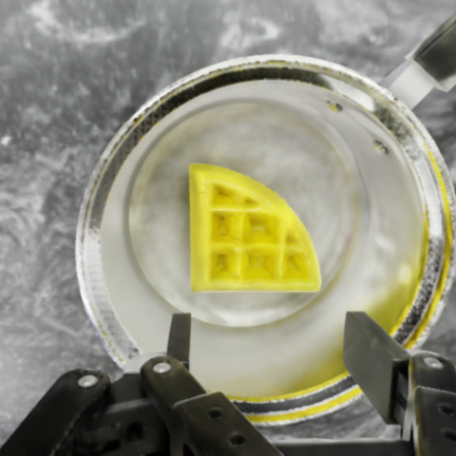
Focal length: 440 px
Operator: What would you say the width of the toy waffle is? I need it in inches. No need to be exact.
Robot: 3 inches.
